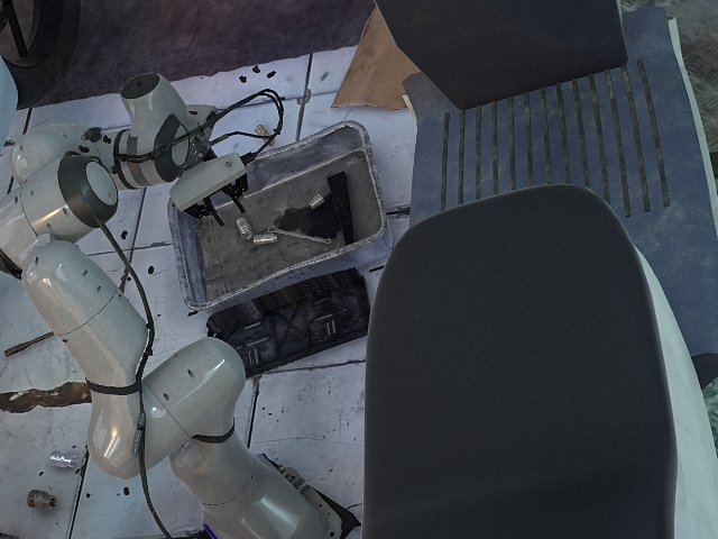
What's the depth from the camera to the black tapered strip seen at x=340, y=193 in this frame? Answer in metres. I'd say 3.38 m.
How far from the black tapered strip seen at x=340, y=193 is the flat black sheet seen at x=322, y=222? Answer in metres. Close to 0.06 m.
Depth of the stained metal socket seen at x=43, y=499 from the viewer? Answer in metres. The camera is 3.22 m from the stained metal socket seen at x=43, y=499.
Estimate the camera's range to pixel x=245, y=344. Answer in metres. About 3.28 m from the camera.
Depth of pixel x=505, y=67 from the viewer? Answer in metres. Maybe 2.76 m.
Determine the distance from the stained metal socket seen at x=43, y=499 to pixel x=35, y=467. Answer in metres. It's about 0.10 m.
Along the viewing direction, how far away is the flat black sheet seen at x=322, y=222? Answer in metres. Looks like 3.38 m.
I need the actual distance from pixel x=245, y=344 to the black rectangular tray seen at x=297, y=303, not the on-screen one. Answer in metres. About 0.11 m, straight-line.
